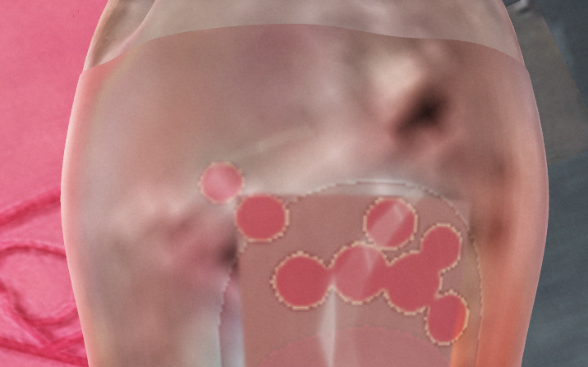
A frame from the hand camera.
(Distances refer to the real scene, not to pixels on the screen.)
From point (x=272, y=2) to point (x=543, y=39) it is 16 cm.
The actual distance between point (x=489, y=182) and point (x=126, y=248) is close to 4 cm.
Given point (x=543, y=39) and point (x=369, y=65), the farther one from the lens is point (x=543, y=39).
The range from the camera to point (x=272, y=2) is 11 cm.
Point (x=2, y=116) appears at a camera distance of 26 cm.
